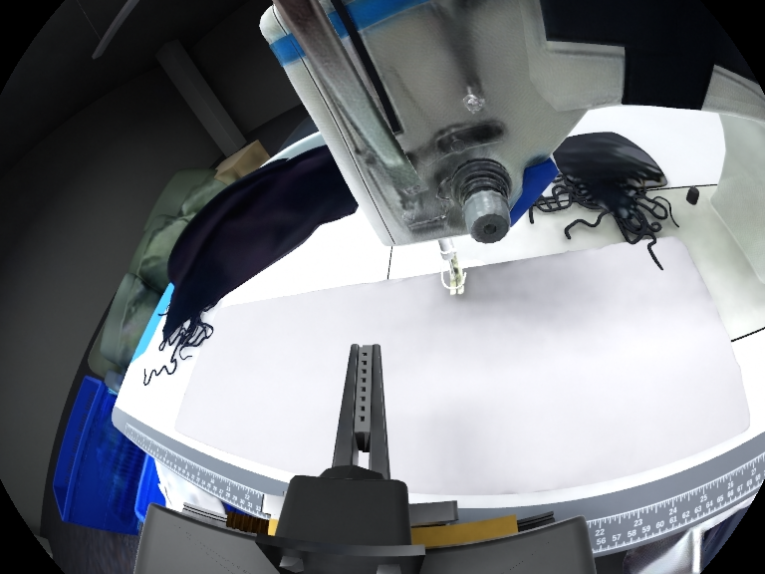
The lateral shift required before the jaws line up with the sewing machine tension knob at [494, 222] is 4.5 cm right.
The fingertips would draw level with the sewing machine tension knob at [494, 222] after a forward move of 1.1 cm.
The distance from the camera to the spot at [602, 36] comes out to 5.0 cm.
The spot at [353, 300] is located 14.1 cm from the end effector's fingertips.
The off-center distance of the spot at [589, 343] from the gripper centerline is 14.3 cm right.
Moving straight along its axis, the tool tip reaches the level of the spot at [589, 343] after 2.1 cm.
